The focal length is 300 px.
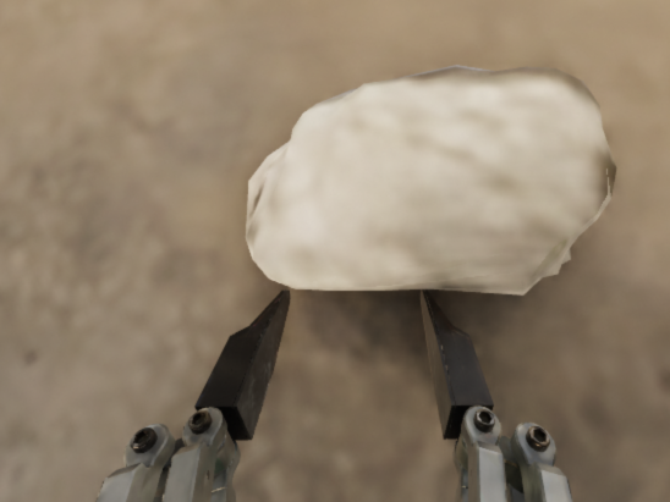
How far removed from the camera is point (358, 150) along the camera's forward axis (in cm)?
11.3

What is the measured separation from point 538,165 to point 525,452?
0.092m

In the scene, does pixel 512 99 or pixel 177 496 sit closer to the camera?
pixel 177 496

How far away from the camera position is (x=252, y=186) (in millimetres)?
156

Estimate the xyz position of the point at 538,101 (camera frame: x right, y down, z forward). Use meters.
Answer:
(0.083, -0.061, 0.107)

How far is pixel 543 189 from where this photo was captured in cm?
9.7

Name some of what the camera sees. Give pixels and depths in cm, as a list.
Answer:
- large off-white chunk [504, 225]: 9.7 cm

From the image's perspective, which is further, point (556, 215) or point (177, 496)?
point (556, 215)

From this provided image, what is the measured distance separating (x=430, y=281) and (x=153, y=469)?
0.093 metres

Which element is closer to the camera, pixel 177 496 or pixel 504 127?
pixel 177 496

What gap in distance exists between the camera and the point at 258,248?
0.409 ft

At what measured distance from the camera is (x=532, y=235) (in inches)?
3.80

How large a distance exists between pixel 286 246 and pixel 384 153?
0.052 metres

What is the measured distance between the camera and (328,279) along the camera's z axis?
11.5cm

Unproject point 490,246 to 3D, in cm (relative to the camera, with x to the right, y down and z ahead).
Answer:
(5.5, -0.2, 9.7)

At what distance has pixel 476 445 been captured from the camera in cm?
7.0

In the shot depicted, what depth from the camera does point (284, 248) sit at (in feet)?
0.392
